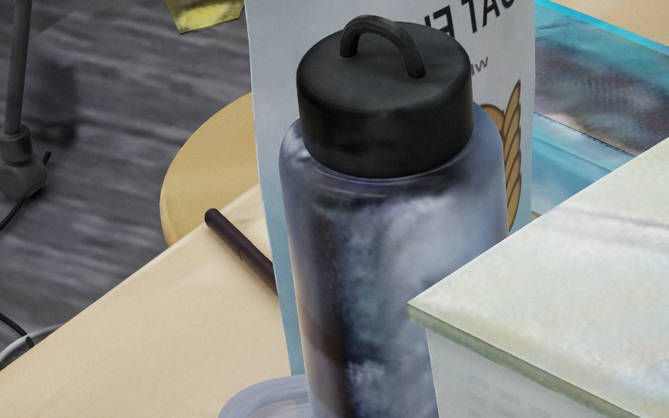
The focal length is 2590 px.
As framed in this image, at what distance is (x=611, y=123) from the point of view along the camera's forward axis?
1332 millimetres

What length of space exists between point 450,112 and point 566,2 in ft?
1.878

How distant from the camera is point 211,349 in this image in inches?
50.68

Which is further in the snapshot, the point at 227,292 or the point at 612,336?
the point at 227,292

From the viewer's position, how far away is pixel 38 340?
9.415 ft

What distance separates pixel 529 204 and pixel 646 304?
0.297 meters

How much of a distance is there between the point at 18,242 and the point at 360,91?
2086 mm

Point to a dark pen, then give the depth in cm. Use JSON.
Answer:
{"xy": [257, 266], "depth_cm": 132.2}

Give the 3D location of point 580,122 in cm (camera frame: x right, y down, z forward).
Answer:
(12.7, -4.5, 133.5)

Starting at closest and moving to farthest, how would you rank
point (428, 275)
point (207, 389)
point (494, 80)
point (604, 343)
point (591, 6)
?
point (604, 343) < point (428, 275) < point (494, 80) < point (207, 389) < point (591, 6)

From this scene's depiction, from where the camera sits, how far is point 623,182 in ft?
3.214

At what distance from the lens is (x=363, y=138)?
0.970 meters

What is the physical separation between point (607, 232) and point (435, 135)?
0.244 ft

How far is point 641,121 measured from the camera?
1332 mm

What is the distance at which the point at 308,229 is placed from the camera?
0.998 metres

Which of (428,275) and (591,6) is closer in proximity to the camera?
(428,275)

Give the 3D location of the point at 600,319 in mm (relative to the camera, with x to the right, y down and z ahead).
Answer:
(95, 39, 924)

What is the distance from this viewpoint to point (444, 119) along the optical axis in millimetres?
975
